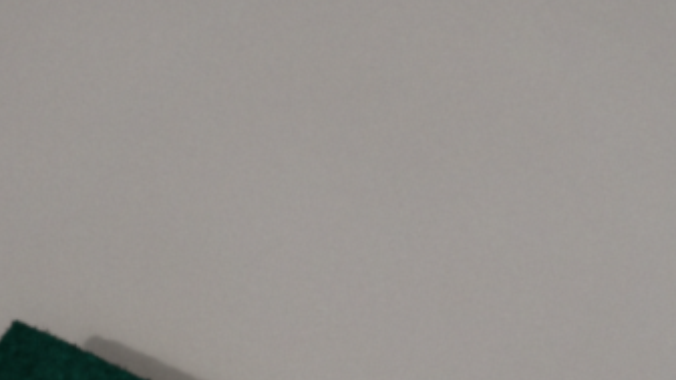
The surface at [475, 67] has a depth from the camera of three hundred seventy-two millimetres.
The surface at [238, 226] is at a depth of three hundred forty-five millimetres.
Straight-line distance, the surface at [123, 190] to the surface at [109, 19]: seventy-five millimetres.
The picture puts the surface at [89, 238] at a depth of three hundred forty-seven millimetres.
The camera is separated from the surface at [528, 43] by three hundred seventy-six millimetres.
In camera coordinates, the surface at [123, 190] has a depth of three hundred fifty-six millimetres.
The camera sees the surface at [353, 226] at a depth of three hundred forty-one millimetres.
The range from the camera to the surface at [109, 19] is three hundred ninety-seven millimetres.
